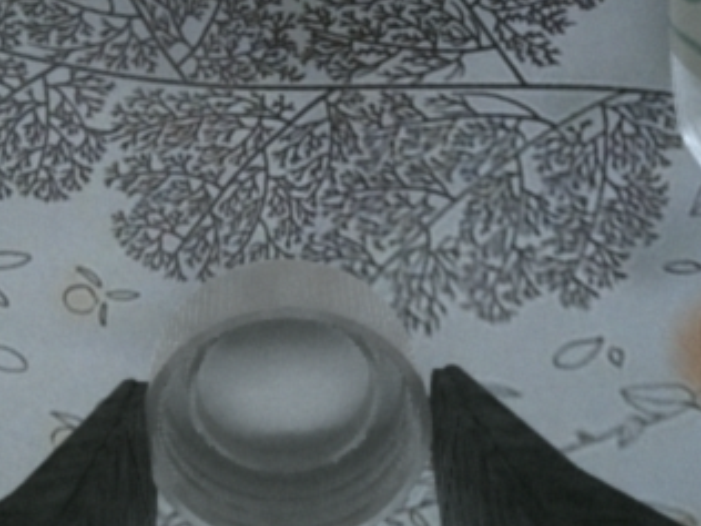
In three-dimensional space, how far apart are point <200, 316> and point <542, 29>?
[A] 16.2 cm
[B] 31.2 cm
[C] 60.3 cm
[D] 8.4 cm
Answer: [D]
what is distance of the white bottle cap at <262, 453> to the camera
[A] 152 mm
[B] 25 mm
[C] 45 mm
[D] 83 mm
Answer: [A]
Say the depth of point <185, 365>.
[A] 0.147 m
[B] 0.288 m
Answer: [A]
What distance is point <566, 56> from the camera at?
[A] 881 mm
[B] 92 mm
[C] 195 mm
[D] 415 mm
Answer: [C]
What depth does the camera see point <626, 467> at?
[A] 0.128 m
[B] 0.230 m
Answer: [B]
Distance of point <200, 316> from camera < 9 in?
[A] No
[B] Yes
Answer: [B]
